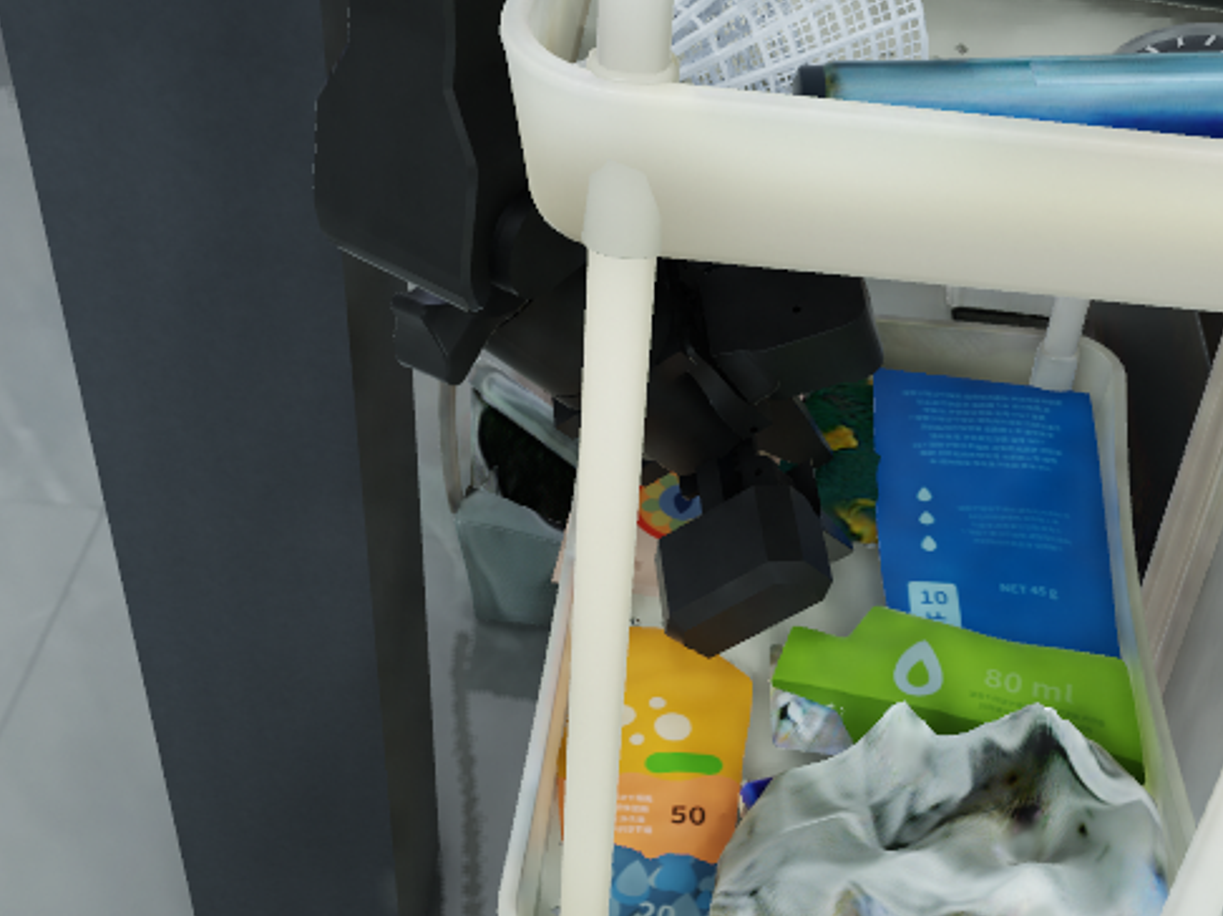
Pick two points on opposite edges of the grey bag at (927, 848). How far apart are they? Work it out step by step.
Real size ≈ 15.0 cm
Opposite edges: (725, 848), (1164, 848)
Size in the image = 1164 - 725 = 439 px
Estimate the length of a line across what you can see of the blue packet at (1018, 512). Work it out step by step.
Real size ≈ 10.1 cm
Opposite edges: (876, 517), (1104, 510)
Size in the image = √((1104 - 876)² + (517 - 510)²) = 228 px
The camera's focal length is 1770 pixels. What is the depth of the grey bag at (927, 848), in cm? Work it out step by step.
Distance from the camera = focal length × real size / size in the image = 1770 × 15.0 / 439 = 60.5 cm
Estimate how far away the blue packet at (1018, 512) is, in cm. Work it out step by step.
Distance from the camera = focal length × real size / size in the image = 1770 × 10.1 / 228 = 78.4 cm
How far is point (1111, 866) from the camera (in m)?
0.592
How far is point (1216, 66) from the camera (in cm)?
36.3
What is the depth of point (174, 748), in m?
1.090
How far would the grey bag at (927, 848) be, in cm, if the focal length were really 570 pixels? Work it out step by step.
Distance from the camera = focal length × real size / size in the image = 570 × 15.0 / 439 = 19.5 cm
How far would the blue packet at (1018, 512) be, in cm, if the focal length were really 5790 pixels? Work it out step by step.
Distance from the camera = focal length × real size / size in the image = 5790 × 10.1 / 228 = 256.5 cm
